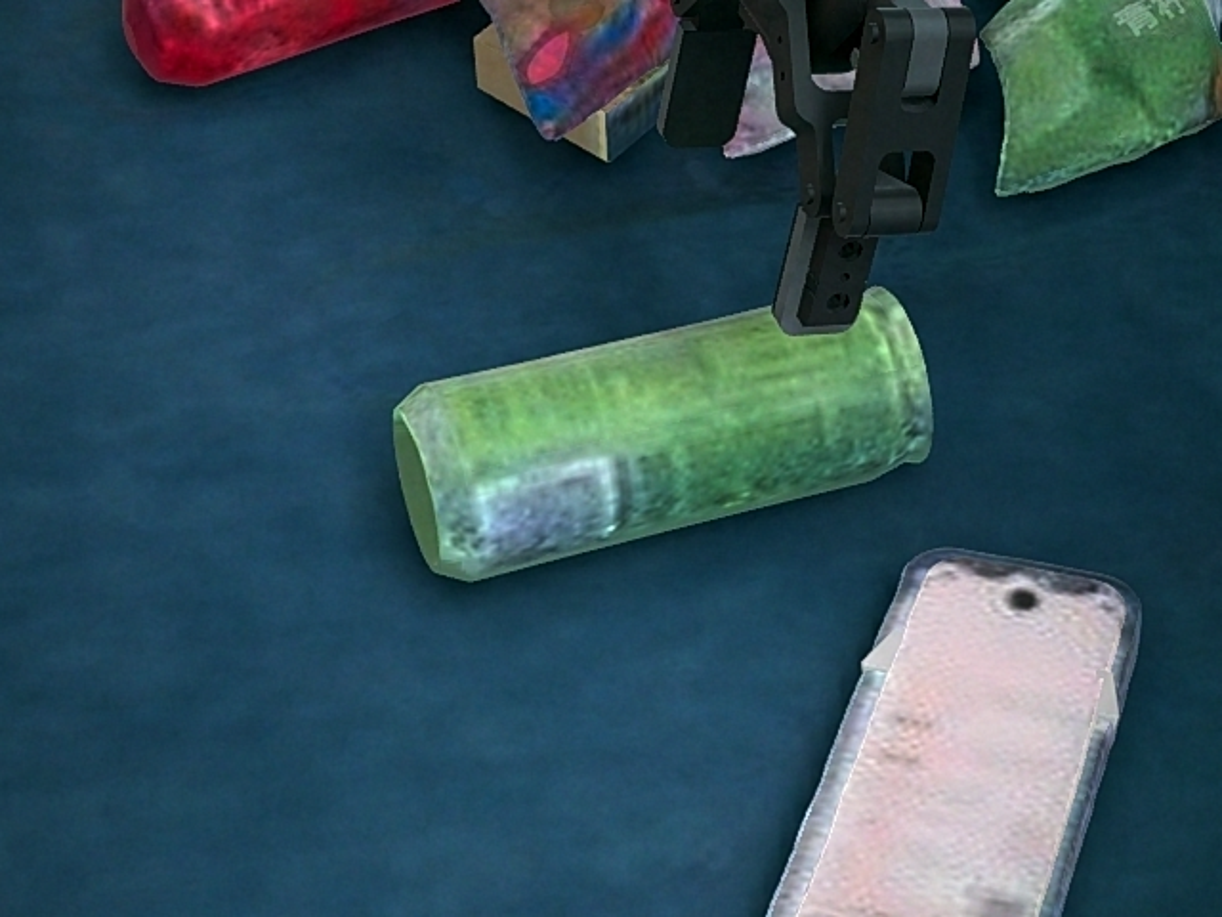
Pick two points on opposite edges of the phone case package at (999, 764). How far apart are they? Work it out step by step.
Real span ≈ 6.8 cm
Edge pixels: (844, 717), (1095, 794)
Span in the image = √((1095 - 844)² + (794 - 717)²) = 263 px
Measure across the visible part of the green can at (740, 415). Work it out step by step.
Real span ≈ 15.4 cm
Edge pixels: (403, 492), (927, 374)
Span in the image = √((927 - 403)² + (492 - 374)²) = 537 px
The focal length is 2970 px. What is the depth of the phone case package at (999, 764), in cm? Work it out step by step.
Distance = focal length · real span / span in the image = 2970 · 6.8 / 263 = 76.8 cm
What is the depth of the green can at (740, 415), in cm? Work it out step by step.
Distance = focal length · real span / span in the image = 2970 · 15.4 / 537 = 85.2 cm
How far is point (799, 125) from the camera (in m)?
0.75
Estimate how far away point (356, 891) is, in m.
0.76
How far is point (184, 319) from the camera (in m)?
0.94
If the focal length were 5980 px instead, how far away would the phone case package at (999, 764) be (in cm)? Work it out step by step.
Distance = focal length · real span / span in the image = 5980 · 6.8 / 263 = 154.6 cm
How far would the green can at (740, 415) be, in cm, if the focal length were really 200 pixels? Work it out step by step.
Distance = focal length · real span / span in the image = 200 · 15.4 / 537 = 5.7 cm
